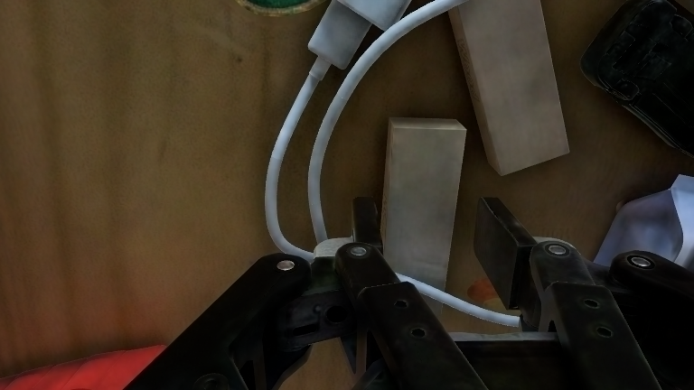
<question>Estimate depth: the white charger cable at (315, 168). In millimetres, please.</question>
<answer>Roughly 146 mm.</answer>
<question>How much distance separates the camera from the spot at pixel (685, 138) (millimetres)?</question>
<answer>About 162 mm from the camera.</answer>
<question>Check whether the wooden blocks at (519, 120) lies at a greater depth than the spot at pixel (323, 204). Yes or no?</question>
<answer>no</answer>
<question>what depth is the spot at pixel (57, 344) at
In millimetres, please.</question>
<answer>Estimated at 204 mm.</answer>
<question>Find the difference in distance from the camera, the spot at pixel (126, 129) versus the spot at pixel (560, 348). In millimetres, please.</question>
<answer>About 77 mm.</answer>
<question>If I'm looking through this camera, how far away is the spot at pixel (88, 301) (millimetres)?</question>
<answer>Depth: 197 mm.</answer>
<question>What distance separates the white charger cable at (315, 168) from the wooden blocks at (519, 120) (millimetres)?</question>
<answer>Looks like 69 mm.</answer>
<question>Is the spot at pixel (633, 375) less than 150 mm out from the lens? Yes or no?</question>
<answer>yes</answer>
